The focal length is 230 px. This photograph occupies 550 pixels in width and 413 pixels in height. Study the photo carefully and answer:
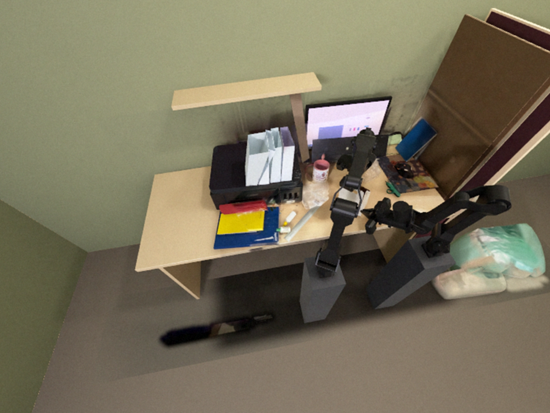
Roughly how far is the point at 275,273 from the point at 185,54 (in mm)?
1426

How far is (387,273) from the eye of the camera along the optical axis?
1.275m

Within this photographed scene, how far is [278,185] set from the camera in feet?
3.536

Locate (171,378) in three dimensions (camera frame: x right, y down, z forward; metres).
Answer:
(-0.622, 1.034, 1.395)

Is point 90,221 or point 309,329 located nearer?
point 309,329

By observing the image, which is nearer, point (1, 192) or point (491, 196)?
point (491, 196)

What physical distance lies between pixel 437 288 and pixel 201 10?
2026 mm

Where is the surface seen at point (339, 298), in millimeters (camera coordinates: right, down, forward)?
(452, 642, 1605)

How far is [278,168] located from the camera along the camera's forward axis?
1001mm

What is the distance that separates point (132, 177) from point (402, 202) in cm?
144.4

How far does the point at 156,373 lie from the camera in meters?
1.413

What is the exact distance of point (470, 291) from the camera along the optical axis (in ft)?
4.926

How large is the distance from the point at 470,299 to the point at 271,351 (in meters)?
1.384

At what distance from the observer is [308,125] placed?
1208mm

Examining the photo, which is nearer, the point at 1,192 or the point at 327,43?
the point at 327,43

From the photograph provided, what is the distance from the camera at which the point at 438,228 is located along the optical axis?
0.882 meters

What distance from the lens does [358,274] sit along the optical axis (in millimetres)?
1697
